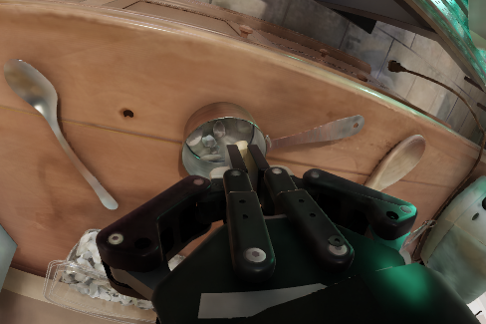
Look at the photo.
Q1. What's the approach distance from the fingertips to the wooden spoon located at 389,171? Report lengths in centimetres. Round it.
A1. 6

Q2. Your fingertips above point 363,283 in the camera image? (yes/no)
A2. Yes.

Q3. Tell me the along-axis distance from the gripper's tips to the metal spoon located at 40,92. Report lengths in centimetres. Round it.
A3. 3

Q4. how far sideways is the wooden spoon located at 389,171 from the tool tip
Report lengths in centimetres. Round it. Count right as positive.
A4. 19

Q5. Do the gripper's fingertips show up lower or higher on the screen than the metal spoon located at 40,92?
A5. Lower.

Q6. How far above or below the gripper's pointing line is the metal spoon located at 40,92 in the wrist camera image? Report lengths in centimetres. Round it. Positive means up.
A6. 4

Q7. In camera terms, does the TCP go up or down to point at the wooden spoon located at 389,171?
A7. down

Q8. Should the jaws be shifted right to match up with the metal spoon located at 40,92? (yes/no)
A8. No.

